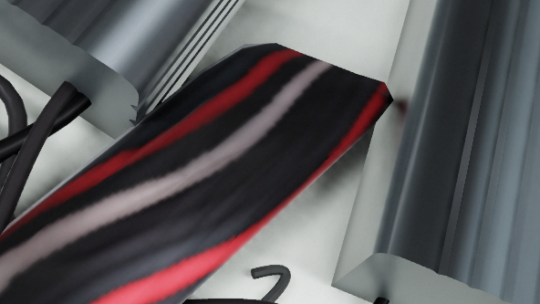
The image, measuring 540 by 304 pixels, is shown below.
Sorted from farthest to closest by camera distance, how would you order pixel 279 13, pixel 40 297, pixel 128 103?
pixel 279 13 → pixel 128 103 → pixel 40 297

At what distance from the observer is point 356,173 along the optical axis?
25.8 centimetres

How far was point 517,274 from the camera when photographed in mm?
203

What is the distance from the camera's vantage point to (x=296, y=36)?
0.277 m

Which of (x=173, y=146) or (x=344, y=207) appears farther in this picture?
(x=344, y=207)

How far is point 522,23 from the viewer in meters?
0.244

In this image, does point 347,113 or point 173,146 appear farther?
point 347,113

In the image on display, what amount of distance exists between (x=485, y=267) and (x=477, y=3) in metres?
0.094

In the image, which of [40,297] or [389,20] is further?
[389,20]

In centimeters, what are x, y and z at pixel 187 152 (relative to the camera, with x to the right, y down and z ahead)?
(-2.5, 0.0, 21.3)

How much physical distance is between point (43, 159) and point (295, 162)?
0.084 metres

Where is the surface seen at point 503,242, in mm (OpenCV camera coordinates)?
(68, 26, 206)

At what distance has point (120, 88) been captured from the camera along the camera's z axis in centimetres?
20.7

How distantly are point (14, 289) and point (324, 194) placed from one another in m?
0.110

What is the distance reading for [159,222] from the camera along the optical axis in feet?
0.661

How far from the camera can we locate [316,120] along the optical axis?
232 mm

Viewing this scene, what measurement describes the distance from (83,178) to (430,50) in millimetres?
120

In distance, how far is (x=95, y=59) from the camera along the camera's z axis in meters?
0.201

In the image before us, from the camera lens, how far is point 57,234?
19.6cm

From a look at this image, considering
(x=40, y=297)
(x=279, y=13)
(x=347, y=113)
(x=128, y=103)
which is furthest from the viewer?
(x=279, y=13)

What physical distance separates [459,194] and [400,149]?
2.2 centimetres

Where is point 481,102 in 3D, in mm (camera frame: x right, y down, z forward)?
(68, -16, 225)

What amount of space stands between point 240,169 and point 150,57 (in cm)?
4.3
